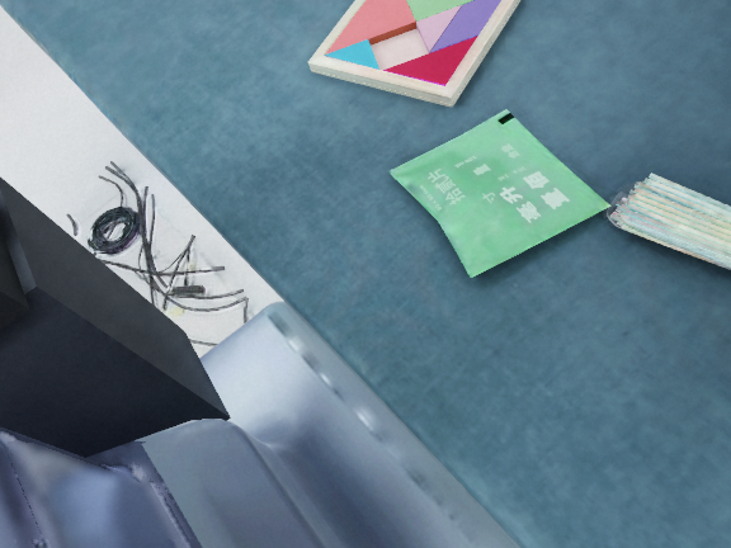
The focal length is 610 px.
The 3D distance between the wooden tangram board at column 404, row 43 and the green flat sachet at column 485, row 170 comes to 13.9 cm.
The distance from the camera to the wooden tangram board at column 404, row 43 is 45.1 cm.
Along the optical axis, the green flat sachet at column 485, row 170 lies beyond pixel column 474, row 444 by 6.7 cm.
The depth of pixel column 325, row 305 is 36.3 cm.
